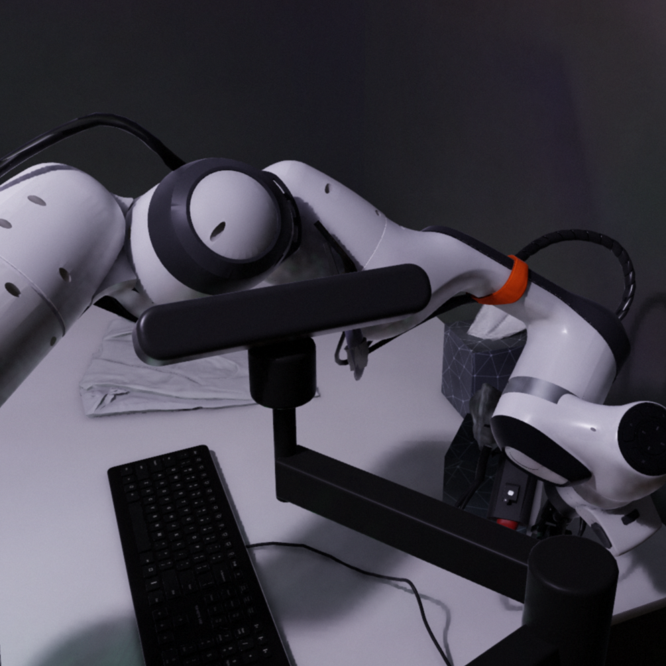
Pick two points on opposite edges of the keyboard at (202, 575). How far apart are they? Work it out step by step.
Real span: about 13.7 cm
Endpoints: (131, 596), (251, 561)
Span in the image = sqrt((251 - 131)^2 + (596 - 561)^2) = 125 px
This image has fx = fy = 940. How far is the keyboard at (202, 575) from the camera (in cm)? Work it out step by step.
Depth = focal length * real span / span in the image = 940 * 13.7 / 125 = 103.0 cm
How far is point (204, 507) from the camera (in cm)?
119.6
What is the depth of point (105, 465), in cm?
130.3
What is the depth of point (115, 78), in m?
1.797
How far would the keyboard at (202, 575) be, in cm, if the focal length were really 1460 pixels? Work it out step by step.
Depth = focal length * real span / span in the image = 1460 * 13.7 / 125 = 160.0 cm
